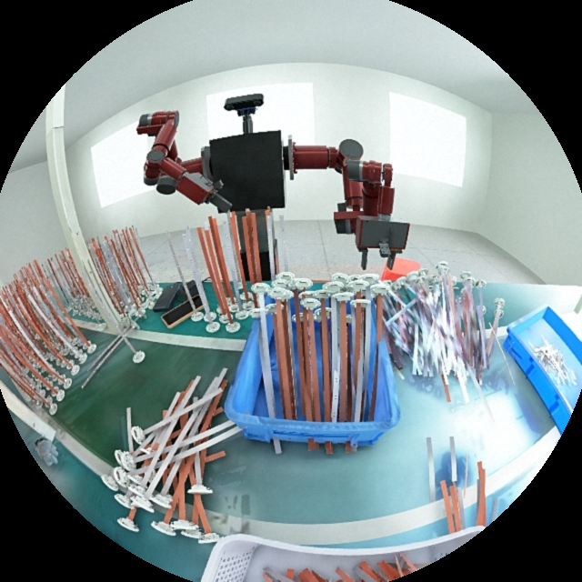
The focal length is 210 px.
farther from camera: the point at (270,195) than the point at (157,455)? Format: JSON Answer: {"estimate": true}
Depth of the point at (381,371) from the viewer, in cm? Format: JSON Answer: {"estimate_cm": 33.1}
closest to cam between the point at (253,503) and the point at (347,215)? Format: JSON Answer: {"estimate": "point at (253,503)"}
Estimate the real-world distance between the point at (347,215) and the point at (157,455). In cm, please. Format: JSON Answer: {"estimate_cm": 82.9}
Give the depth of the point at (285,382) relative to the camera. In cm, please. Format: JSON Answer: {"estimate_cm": 36.0}
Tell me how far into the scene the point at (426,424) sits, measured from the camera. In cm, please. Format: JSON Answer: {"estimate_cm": 31.1}
